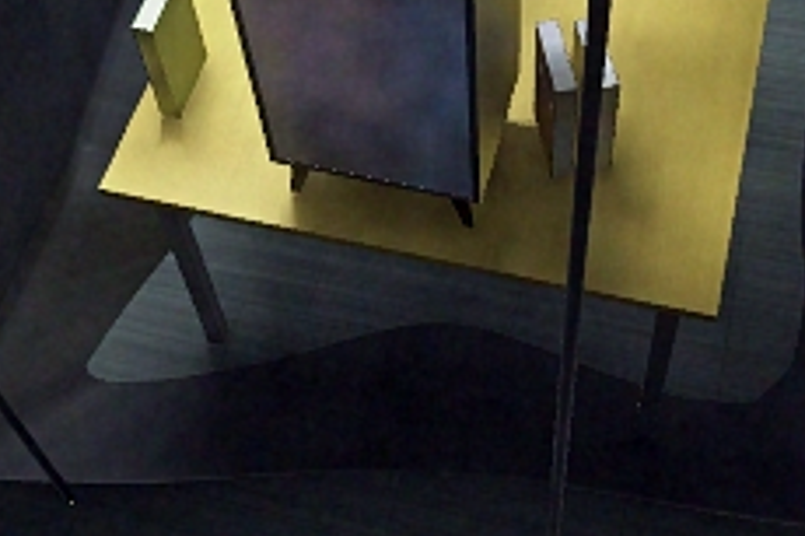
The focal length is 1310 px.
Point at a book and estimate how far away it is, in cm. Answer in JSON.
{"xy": [551, 71], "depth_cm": 231.8}
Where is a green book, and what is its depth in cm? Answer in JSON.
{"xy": [166, 47], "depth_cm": 253.1}
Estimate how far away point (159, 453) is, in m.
3.033
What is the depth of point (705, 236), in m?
2.408
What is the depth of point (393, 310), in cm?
322.5
